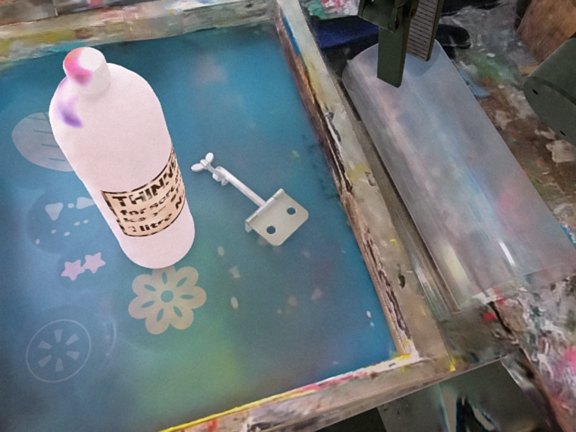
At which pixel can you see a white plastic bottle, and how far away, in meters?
(154, 211), 0.420 meters

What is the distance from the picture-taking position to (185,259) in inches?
20.59

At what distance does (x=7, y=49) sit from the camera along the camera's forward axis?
632mm

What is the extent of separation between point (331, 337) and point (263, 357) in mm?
69

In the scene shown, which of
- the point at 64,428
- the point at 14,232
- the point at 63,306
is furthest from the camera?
the point at 14,232

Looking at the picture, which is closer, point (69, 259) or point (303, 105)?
point (69, 259)

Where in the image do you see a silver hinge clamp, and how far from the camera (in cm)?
[283,222], 52.3 cm

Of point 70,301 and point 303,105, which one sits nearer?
point 70,301

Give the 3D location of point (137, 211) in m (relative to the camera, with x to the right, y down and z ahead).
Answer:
(-0.123, -0.004, 0.408)

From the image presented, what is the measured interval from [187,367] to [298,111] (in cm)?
33.3

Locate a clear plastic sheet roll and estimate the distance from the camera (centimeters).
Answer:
[481,208], 48.2 centimeters

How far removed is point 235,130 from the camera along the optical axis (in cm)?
60.6

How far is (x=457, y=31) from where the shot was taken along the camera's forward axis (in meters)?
0.69

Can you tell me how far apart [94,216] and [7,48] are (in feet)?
0.89

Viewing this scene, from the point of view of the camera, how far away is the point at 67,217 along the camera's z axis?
0.54m

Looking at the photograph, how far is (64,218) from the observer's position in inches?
21.24

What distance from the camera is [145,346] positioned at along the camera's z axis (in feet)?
1.57

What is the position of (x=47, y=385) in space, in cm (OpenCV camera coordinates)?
(-22.1, 15.5, 45.8)

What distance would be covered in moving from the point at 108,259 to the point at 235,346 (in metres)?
0.16

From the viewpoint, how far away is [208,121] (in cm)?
61.1
